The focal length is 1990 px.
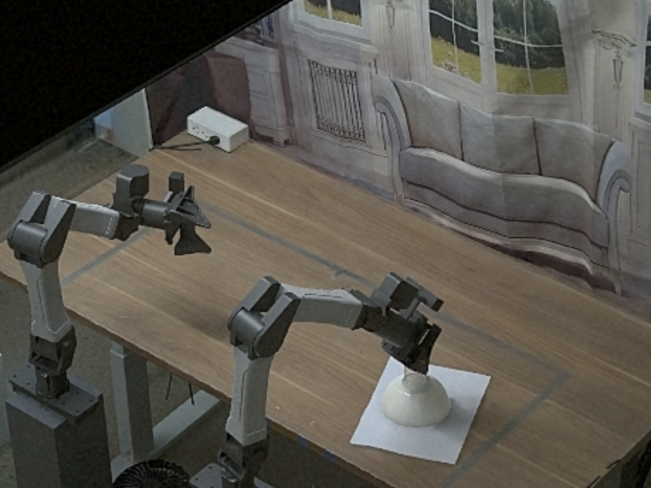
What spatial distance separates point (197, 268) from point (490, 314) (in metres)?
0.66

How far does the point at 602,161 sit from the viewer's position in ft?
13.52

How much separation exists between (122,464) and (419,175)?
1.21 meters

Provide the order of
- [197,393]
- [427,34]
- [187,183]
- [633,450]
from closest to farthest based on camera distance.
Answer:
1. [633,450]
2. [427,34]
3. [187,183]
4. [197,393]

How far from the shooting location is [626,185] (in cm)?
407.9

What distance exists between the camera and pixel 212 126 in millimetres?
4786

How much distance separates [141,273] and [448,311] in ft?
2.26

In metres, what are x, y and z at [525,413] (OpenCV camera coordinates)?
(0.401, 0.340, 3.995)

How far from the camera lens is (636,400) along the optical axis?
4.02m

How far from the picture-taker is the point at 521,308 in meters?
4.27

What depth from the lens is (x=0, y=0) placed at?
2.13m

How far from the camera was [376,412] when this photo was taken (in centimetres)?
400.5

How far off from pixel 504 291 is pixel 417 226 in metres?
0.30

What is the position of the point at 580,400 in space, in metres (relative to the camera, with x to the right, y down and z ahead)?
(0.516, 0.317, 4.024)

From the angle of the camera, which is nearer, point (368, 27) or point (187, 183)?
point (368, 27)

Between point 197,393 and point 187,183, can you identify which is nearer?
point 187,183

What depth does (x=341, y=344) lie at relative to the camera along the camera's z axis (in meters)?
4.19
